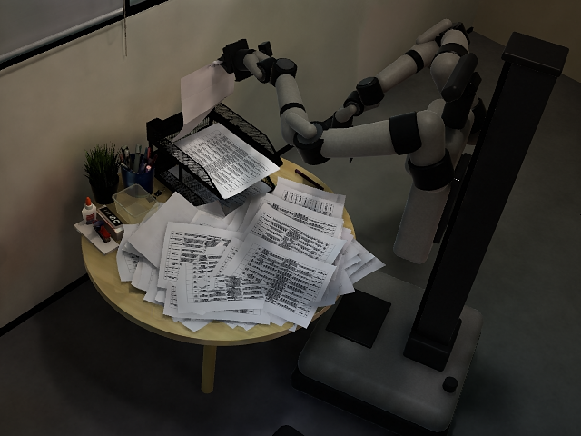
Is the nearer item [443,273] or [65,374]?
[443,273]

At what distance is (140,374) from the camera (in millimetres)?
2417

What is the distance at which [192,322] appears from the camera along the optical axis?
202.5 centimetres

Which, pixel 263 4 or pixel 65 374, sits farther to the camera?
pixel 263 4

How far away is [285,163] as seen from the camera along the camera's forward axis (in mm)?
2540

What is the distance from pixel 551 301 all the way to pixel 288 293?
3.941 feet

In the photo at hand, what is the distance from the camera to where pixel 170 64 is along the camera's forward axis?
242.4cm

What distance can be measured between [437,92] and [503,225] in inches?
35.98

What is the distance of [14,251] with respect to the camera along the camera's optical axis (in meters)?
2.32

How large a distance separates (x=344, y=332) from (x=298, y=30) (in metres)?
1.17

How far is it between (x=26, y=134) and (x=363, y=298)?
3.667 ft

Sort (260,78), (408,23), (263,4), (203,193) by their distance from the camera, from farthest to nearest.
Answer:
(408,23), (263,4), (203,193), (260,78)

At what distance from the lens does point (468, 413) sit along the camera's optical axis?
244.7cm

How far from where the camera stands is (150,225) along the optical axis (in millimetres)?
2182

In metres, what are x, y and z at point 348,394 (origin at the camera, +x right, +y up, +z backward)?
(0.171, -0.523, -2.312)

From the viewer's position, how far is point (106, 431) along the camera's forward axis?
2.27m

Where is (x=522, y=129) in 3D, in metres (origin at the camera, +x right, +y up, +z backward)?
(0.517, 0.197, -1.741)
